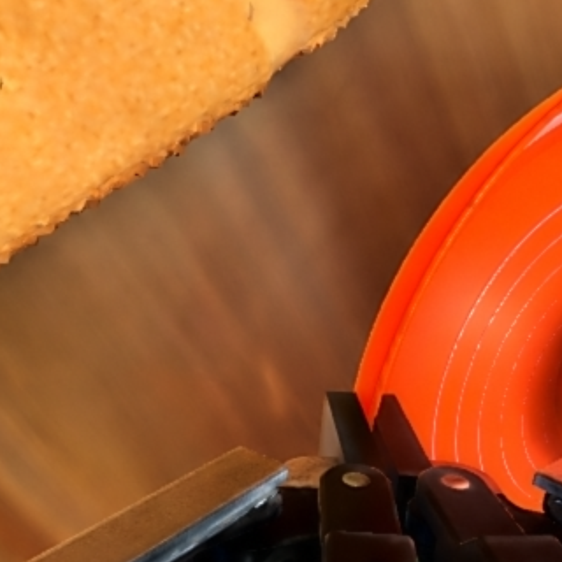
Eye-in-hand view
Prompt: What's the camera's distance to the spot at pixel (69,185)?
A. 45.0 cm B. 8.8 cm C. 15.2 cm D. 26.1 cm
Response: C.

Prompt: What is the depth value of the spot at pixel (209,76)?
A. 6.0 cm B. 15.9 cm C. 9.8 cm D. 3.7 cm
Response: B.

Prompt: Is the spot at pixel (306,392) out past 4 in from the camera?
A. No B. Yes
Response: B.

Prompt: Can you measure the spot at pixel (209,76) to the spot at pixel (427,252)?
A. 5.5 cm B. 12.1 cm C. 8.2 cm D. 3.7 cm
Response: A.

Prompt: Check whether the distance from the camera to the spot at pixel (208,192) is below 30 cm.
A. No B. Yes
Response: B.

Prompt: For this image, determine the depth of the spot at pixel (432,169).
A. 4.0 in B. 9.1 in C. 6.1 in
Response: B.

